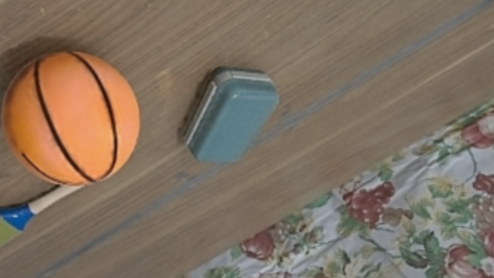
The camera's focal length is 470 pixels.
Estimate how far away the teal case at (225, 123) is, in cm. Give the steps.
Actual size ≈ 11.8 cm
Endpoints: (207, 161), (253, 69)
Size in pixels = √((253 − 207)² + (161 − 69)²) = 103 px
Distance from the camera = focal length × actual size / size in pixels = 470 × 11.8 / 103 = 53.8 cm
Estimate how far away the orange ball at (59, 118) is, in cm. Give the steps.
Actual size ≈ 11.2 cm
Endpoints: (1, 118), (140, 118)
Size in pixels = 140 − 1 = 139 px
Distance from the camera = focal length × actual size / size in pixels = 470 × 11.2 / 139 = 37.9 cm
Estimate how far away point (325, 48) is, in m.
0.571
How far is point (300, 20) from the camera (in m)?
0.518
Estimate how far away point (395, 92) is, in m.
0.713
